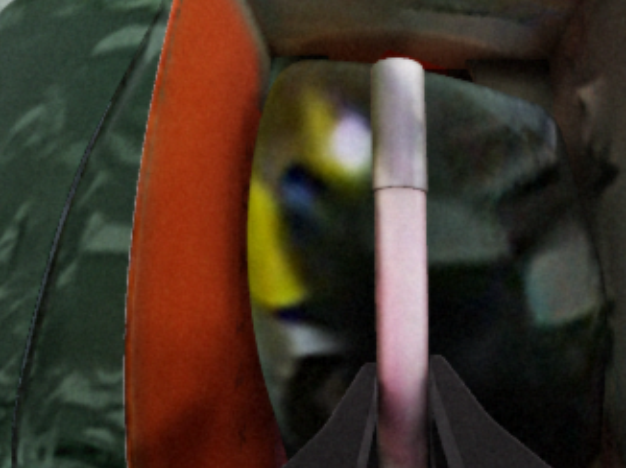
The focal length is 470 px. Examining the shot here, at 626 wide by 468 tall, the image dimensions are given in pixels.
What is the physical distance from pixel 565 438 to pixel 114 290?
0.197m

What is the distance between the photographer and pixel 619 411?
125 mm

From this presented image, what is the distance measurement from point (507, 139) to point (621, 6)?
5.9 centimetres

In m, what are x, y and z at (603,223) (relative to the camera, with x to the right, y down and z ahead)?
(0.097, -0.005, 0.136)

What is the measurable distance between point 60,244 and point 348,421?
19.5 centimetres

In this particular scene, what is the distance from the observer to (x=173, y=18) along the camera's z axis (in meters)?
0.105

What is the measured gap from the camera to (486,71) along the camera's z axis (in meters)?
0.195

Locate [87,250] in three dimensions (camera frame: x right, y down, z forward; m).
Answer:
(-0.111, 0.006, 0.213)

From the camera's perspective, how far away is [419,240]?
0.102 meters

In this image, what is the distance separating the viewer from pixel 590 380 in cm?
13.3

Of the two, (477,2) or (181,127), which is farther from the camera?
(477,2)

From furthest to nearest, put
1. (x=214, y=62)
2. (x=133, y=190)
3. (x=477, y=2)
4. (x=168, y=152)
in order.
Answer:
(x=133, y=190), (x=477, y=2), (x=214, y=62), (x=168, y=152)

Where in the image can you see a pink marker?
[402, 221]

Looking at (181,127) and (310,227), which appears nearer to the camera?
(181,127)

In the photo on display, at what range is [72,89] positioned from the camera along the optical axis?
0.756 feet

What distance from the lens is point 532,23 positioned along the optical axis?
0.539 feet

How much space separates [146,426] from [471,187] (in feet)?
0.351

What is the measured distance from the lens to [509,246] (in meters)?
0.132
